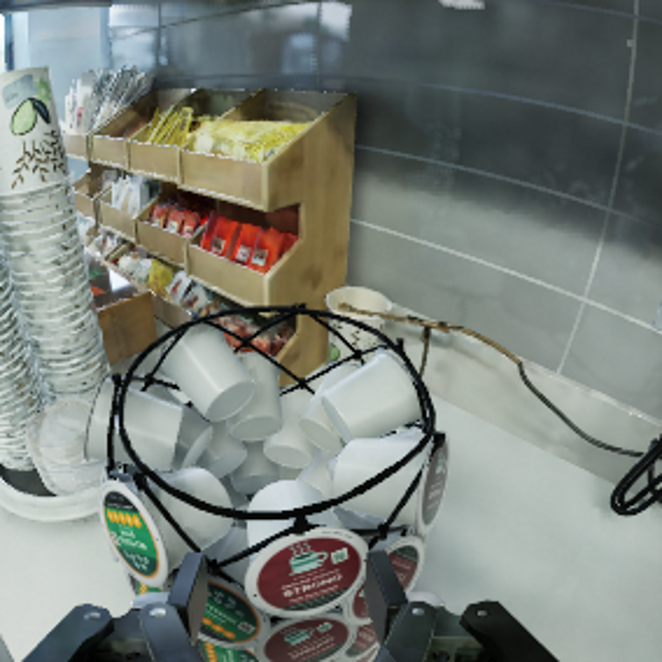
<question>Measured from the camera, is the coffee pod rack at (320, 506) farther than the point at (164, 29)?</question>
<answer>No.</answer>
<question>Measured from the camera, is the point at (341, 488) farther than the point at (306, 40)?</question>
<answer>No.</answer>
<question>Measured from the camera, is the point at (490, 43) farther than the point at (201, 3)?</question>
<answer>No.</answer>
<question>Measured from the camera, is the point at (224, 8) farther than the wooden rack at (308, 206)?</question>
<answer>Yes.</answer>
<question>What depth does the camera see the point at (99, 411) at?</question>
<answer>7.7 inches.</answer>
